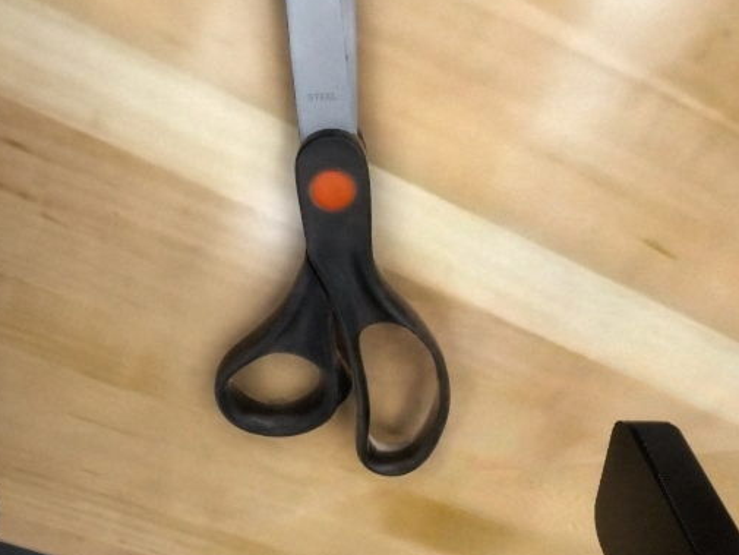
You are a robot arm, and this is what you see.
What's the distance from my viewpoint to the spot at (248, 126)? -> The distance between the lens and the spot at (248, 126) is 15.2cm.
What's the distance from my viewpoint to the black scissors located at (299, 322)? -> The distance between the lens and the black scissors located at (299, 322) is 17.2cm.
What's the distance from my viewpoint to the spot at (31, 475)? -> The distance between the lens and the spot at (31, 475) is 22.0cm.
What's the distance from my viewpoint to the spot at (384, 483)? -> The distance between the lens and the spot at (384, 483) is 22.4cm.
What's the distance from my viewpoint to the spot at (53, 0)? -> The distance between the lens and the spot at (53, 0) is 13.5cm.
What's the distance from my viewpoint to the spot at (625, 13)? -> The distance between the lens and the spot at (625, 13) is 13.8cm.
